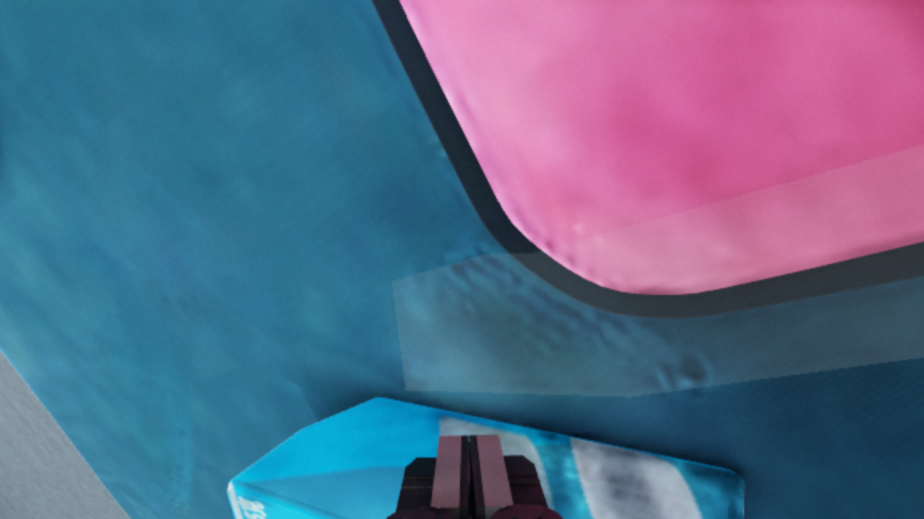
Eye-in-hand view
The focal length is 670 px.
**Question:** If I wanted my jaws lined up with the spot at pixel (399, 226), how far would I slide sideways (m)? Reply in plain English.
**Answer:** About 0.019 m to the left, I think.

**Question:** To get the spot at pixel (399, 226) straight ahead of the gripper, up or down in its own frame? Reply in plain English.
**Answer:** Go up.

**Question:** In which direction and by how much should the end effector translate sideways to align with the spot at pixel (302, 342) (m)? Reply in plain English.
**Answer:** Best guess: 0.057 m to the left.

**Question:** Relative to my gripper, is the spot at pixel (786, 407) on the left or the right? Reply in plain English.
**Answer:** I'd say right.

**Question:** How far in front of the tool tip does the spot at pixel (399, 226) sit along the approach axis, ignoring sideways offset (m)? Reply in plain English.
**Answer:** Around 0.051 m to go.

